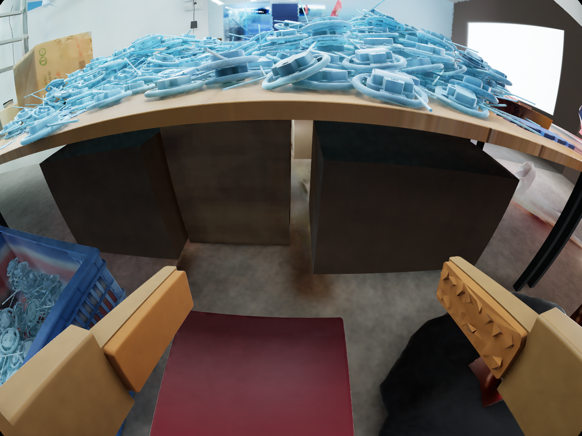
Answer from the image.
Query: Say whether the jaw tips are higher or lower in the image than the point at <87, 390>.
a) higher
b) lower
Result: a)
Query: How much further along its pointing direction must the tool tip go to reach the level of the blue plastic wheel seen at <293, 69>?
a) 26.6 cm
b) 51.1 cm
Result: a)
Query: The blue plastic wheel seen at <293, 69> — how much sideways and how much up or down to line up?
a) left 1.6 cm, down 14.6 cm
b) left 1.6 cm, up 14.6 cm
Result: b)
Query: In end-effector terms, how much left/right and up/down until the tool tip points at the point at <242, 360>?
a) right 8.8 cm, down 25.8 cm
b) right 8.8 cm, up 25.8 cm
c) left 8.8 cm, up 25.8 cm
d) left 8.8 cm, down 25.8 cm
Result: d)
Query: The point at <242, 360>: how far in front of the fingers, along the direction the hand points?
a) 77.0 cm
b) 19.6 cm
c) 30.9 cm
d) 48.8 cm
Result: b)
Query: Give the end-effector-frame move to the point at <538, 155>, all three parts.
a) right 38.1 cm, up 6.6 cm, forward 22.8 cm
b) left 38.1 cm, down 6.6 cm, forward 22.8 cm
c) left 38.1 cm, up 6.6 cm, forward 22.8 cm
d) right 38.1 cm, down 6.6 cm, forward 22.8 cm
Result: a)
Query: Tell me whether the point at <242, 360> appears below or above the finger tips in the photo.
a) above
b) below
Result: b)
